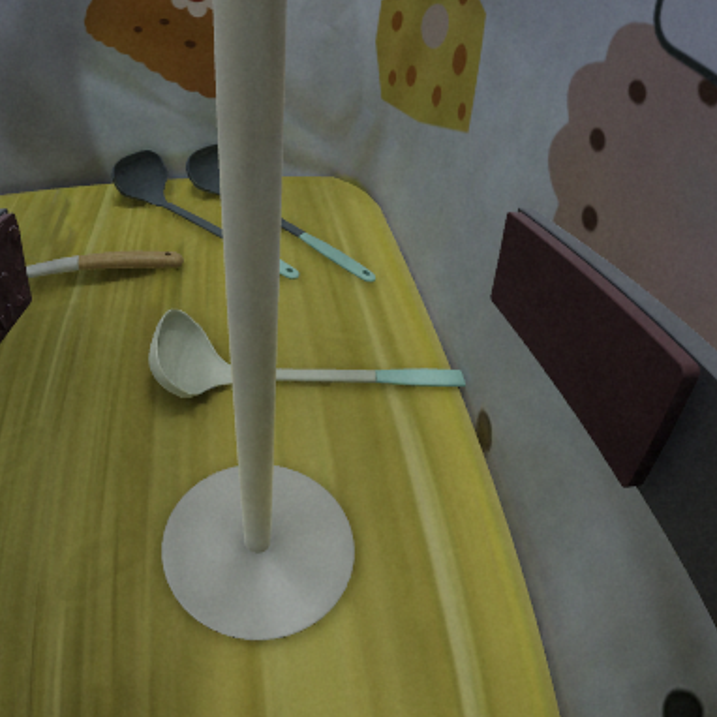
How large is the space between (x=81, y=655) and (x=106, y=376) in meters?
0.258

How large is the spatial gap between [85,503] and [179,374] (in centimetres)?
14.6

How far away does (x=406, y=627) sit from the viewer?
339 millimetres

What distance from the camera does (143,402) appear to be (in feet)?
1.423

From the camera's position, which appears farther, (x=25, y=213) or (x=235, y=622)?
(x=25, y=213)

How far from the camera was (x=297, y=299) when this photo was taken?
0.551 metres

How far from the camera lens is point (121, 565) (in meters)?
0.333

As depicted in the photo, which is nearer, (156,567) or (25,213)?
(156,567)

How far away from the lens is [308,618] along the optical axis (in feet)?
1.077

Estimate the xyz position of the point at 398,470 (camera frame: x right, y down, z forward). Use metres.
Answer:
(0.035, 0.093, 0.428)

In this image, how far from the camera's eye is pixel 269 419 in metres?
0.229

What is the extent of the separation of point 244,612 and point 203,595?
31 mm

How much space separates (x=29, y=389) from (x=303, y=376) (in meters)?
0.263

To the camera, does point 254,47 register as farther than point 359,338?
No

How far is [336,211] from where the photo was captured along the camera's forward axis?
68.1 cm

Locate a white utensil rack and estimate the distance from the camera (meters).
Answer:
(263, 562), 0.343 meters

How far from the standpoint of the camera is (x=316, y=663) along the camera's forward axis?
31.2cm

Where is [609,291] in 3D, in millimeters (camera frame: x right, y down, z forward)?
(36, -9, 68)

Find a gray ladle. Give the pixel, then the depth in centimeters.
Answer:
[141, 184], 66.2 centimeters
